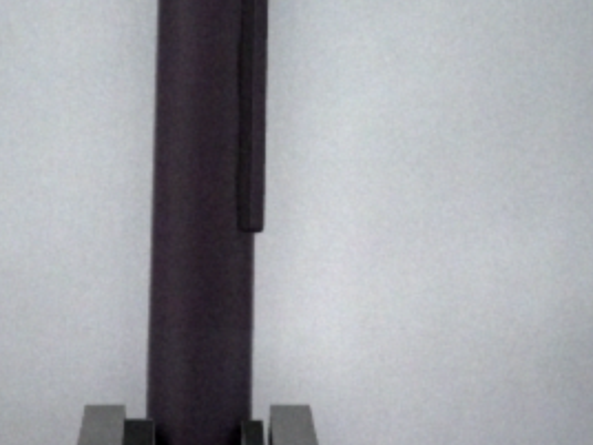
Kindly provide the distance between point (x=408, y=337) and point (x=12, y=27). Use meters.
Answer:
They're about 0.071 m apart.
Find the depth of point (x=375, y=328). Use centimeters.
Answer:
I'd say 17.4 cm.
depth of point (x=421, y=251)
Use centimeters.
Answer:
Depth: 17.6 cm.
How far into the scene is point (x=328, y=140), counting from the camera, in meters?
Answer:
About 0.177 m.
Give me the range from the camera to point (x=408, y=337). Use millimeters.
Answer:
Around 174 mm.
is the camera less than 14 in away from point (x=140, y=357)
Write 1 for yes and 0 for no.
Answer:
1
